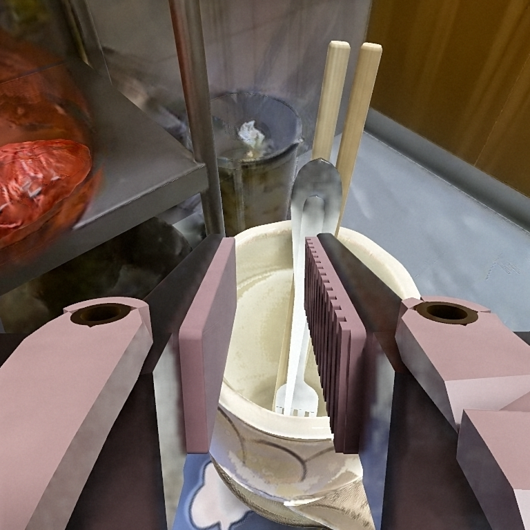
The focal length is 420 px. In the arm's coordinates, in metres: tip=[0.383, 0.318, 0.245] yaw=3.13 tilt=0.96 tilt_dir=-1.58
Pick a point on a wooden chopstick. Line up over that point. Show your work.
Wooden chopstick: pixel (335, 72)
Going straight down, the gripper lands at: (270, 450)
Offset right in the image ≈ 0.020 m
Offset up in the image ≈ 0.061 m
Image right, in the arm's axes = (cos(yaw), sin(yaw)) = (cos(3.13), sin(3.13)) = (-1.000, 0.012)
Image up, in the arm's axes = (-sin(yaw), cos(yaw)) = (-0.012, -1.000)
Move = offset right × image right + offset up × image up = 0.020 × (-1.000, 0.012) + 0.061 × (-0.012, -1.000) = (-0.021, -0.061) m
Target = tip + move = (0.383, 0.318) + (-0.021, -0.061) = (0.362, 0.257) m
Distance to move = √((-0.021)² + (-0.061)²) = 0.065 m
Lined up already (within 0.02 m)? 0.065 ≥ 0.02, so no
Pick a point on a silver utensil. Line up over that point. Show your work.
Silver utensil: pixel (310, 219)
Going straight down, the gripper lands at: (270, 450)
Offset right in the image ≈ 0.015 m
Offset up in the image ≈ 0.043 m
Image right, in the arm's axes = (cos(yaw), sin(yaw)) = (cos(3.13), sin(3.13)) = (-1.000, 0.012)
Image up, in the arm's axes = (-sin(yaw), cos(yaw)) = (-0.012, -1.000)
Move = offset right × image right + offset up × image up = 0.015 × (-1.000, 0.012) + 0.043 × (-0.012, -1.000) = (-0.016, -0.043) m
Target = tip + move = (0.383, 0.318) + (-0.016, -0.043) = (0.367, 0.275) m
Distance to move = √((-0.016)² + (-0.043)²) = 0.046 m
Lined up already (within 0.02 m)? 0.046 ≥ 0.02, so no
